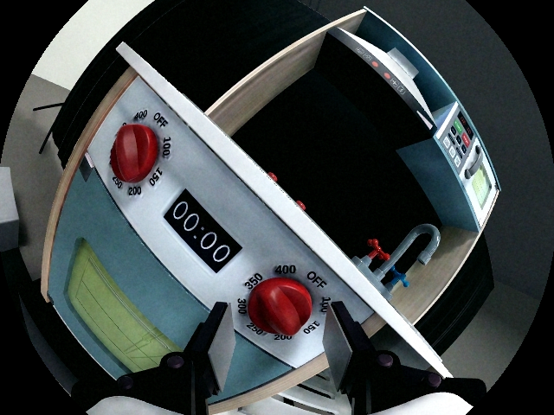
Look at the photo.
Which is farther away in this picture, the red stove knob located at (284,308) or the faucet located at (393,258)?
The faucet lies farther out.
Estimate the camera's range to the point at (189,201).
Its depth is about 10.4cm.
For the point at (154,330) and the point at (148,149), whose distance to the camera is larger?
Looks like the point at (154,330).
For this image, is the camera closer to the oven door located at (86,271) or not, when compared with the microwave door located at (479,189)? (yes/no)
Yes.
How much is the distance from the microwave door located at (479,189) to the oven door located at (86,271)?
Best guess: 63.5cm.
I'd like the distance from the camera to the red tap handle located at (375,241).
29.4cm from the camera.
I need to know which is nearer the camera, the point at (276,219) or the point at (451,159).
The point at (276,219) is nearer.
